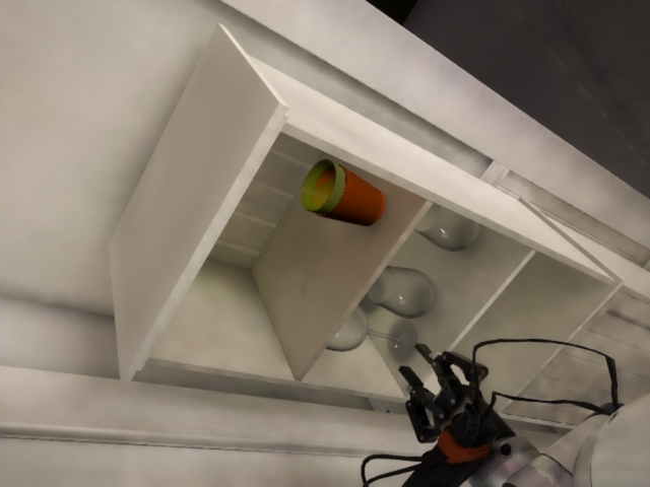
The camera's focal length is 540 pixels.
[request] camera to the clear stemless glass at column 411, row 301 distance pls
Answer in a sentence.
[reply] The distance from the camera to the clear stemless glass at column 411, row 301 is 94.0 centimeters.
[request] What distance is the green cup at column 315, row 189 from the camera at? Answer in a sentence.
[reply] The z-distance from the camera to the green cup at column 315, row 189 is 78.5 centimeters.
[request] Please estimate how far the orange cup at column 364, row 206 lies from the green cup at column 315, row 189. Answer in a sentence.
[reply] The straight-line distance between the orange cup at column 364, row 206 and the green cup at column 315, row 189 is 8.0 centimeters.
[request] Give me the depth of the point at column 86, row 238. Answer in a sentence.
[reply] Along the camera's viewing axis, the point at column 86, row 238 is 91.8 centimeters out.
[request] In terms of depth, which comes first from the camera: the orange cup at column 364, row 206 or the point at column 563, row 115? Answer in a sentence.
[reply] Looking at the orange cup at column 364, row 206 and the point at column 563, row 115, the camera sits closer to the orange cup at column 364, row 206.
